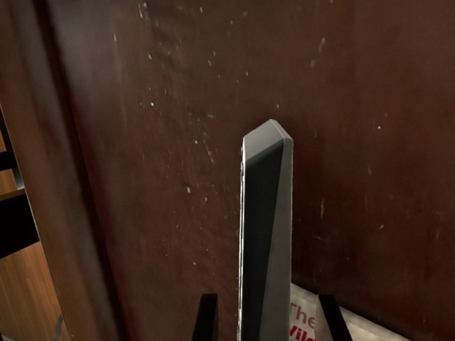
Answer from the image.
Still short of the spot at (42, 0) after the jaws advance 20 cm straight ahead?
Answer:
No
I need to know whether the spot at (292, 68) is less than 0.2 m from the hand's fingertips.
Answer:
Yes
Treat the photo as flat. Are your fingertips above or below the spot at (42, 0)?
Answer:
Below
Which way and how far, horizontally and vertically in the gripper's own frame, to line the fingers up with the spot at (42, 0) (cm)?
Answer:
left 14.1; up 14.7
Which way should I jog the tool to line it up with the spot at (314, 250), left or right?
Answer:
right
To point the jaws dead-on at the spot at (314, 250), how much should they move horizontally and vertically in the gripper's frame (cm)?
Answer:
right 2.5; up 1.6
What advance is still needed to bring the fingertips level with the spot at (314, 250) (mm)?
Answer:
19
